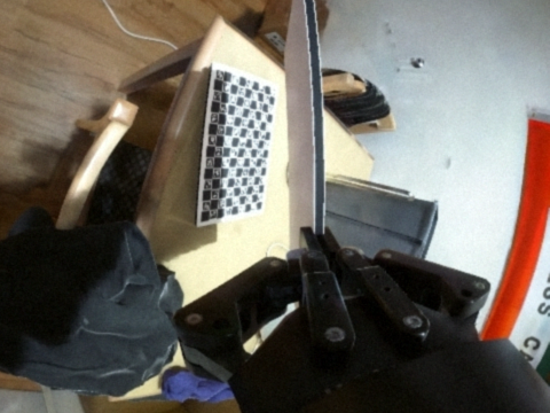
(1) Move the jaws to point at the black jacket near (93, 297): how far each way in cm? Answer in a sentence.
Solution: Translate 20.1 centimeters left and 8.7 centimeters down.
(2) how far ahead along the gripper direction is the black jacket
Give it in cm. Answer in a sentence.
Solution: It's 2.7 centimeters.
